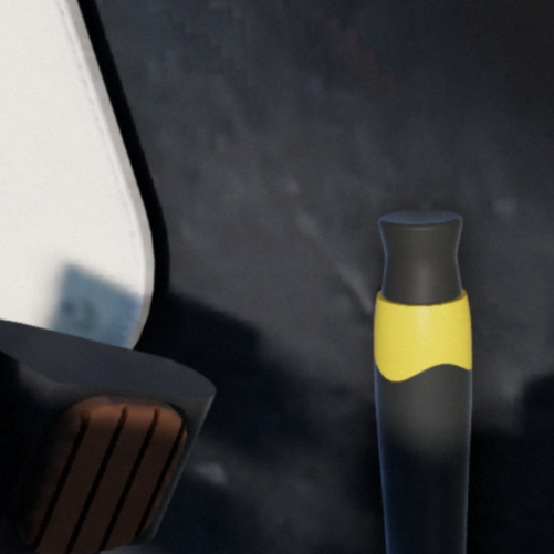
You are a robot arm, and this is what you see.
[request] How much is the distance from the spot at pixel (215, 269) to the spot at pixel (113, 83)? [centimeters] Digits only.
[reply] 3.5
[request] What is the depth value of the spot at pixel (470, 390)? [centimeters] Digits only.
[reply] 12.9
[request] Depth to the spot at pixel (108, 312), please. [centimeters] Digits only.
[reply] 13.8
[request] Let me know the depth of the spot at pixel (215, 269). [centimeters] Digits only.
[reply] 14.7
[request] please estimate depth for the spot at pixel (205, 167)
[centimeters] Digits only.
[reply] 14.3
